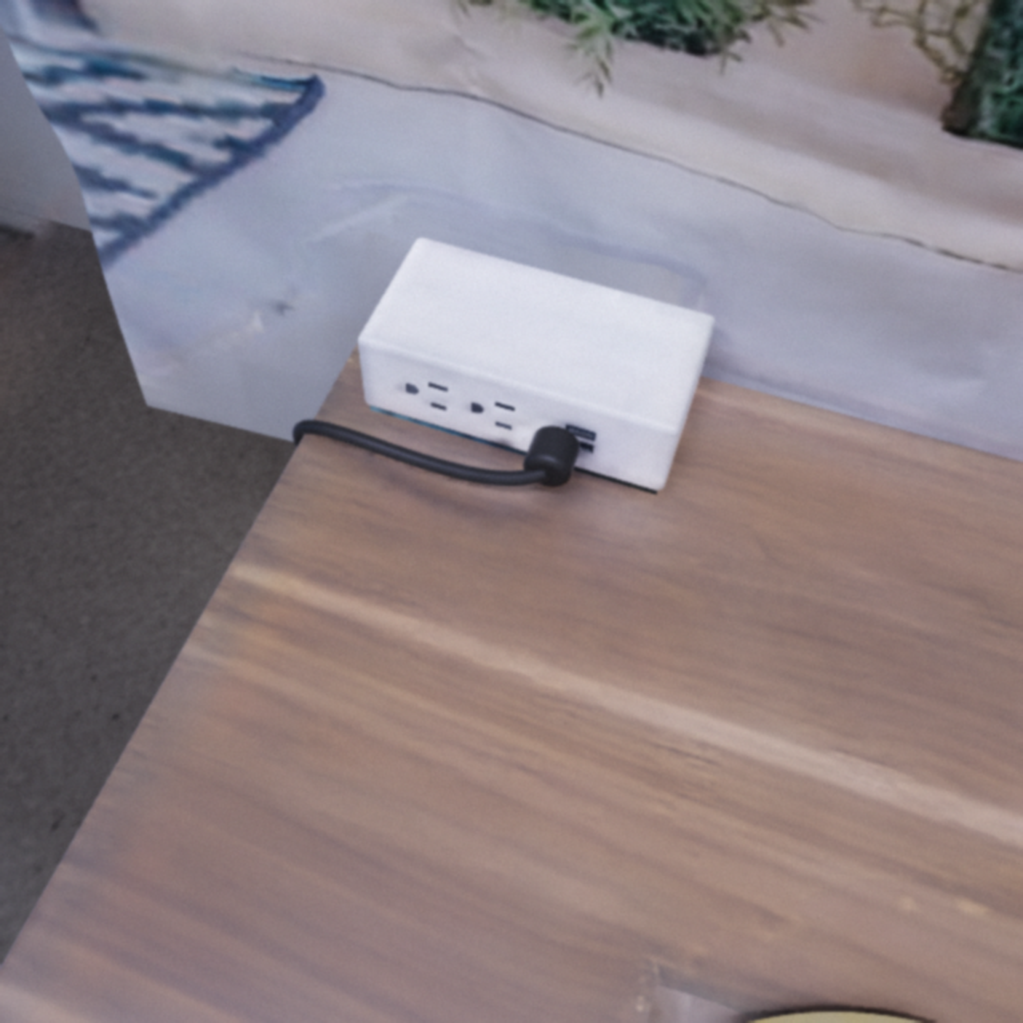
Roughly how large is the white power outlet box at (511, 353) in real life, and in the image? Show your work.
Actual size ~ 13.9 cm
Edge pixels: (374, 313), (690, 407)
Apparent size = sqrt((690 - 374)**2 + (407 - 313)**2) = 330 px
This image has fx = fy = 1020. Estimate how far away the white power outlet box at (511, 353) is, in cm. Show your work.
Depth = focal length * actual size / apparent size = 1020 * 13.9 / 330 = 43.0 cm
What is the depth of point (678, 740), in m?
0.390
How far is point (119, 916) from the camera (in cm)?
35.0
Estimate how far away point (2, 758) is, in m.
1.260
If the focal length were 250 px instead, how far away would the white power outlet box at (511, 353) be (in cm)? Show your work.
Depth = focal length * actual size / apparent size = 250 * 13.9 / 330 = 10.5 cm
